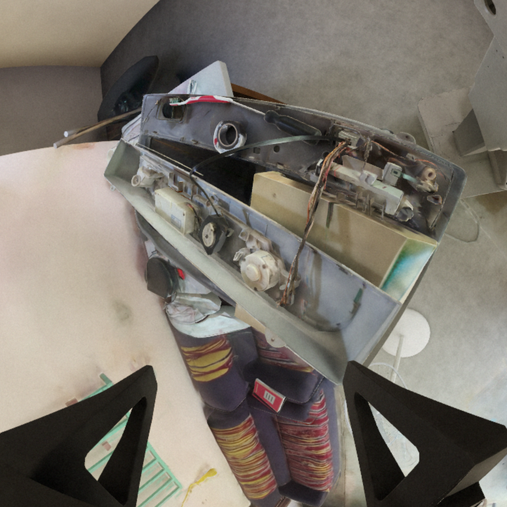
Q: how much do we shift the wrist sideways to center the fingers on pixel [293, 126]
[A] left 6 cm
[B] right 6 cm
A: B
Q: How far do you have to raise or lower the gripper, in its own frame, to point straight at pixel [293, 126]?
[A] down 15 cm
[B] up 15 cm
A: B
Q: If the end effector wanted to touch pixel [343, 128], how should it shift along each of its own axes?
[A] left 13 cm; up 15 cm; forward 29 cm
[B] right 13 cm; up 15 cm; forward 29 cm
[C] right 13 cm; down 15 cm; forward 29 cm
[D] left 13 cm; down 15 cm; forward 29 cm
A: B
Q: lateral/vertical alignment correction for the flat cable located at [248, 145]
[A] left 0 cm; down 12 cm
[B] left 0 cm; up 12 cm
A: B
